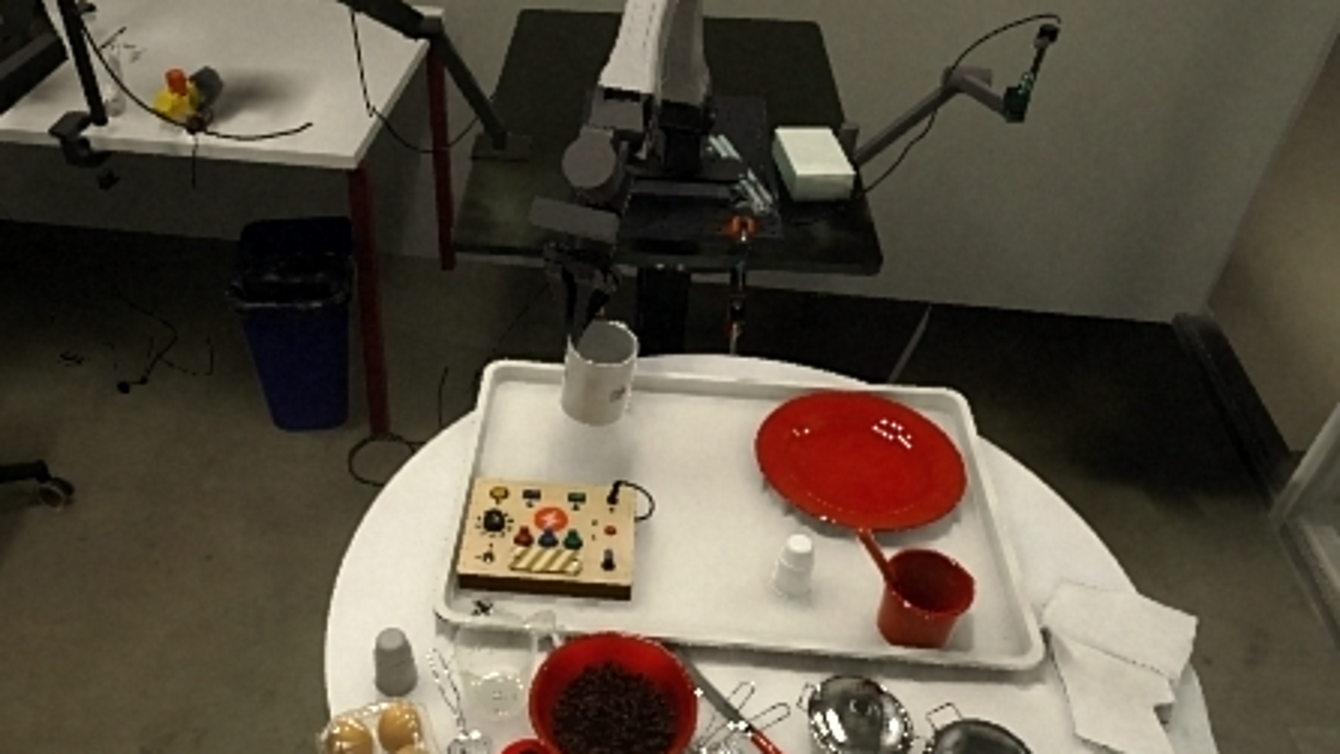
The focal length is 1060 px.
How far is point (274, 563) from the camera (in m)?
2.179
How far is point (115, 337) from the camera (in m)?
2.754
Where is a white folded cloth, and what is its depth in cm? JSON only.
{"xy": [1104, 635], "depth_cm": 112.7}
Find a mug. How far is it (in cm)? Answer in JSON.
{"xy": [605, 377], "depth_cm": 120.7}
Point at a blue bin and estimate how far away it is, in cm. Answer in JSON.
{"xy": [295, 259], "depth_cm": 235.2}
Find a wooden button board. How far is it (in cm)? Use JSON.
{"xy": [509, 545], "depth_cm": 120.0}
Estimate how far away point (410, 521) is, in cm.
127.5
